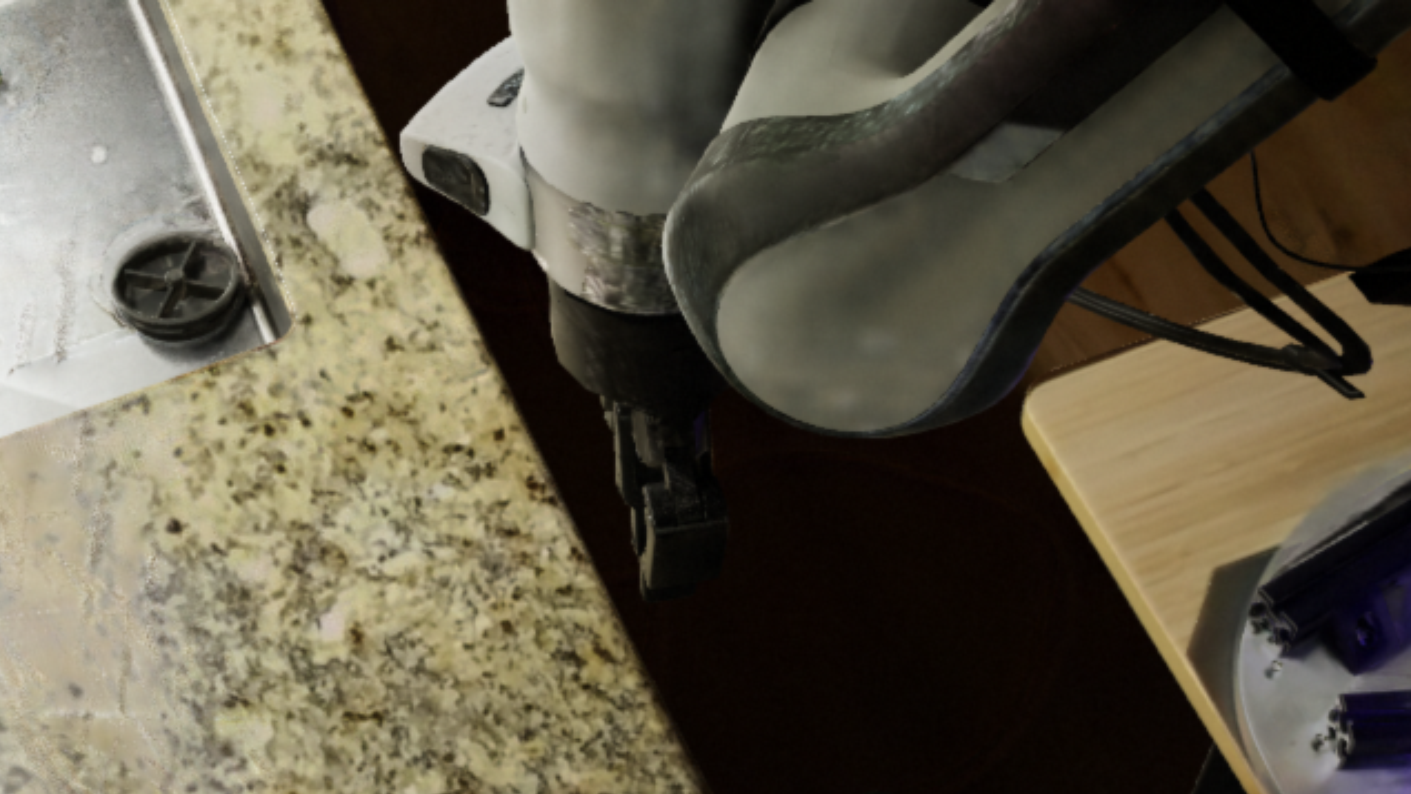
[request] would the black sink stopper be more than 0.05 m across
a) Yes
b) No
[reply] a) Yes
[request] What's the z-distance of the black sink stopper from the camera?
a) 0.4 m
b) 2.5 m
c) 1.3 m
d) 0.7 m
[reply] c) 1.3 m
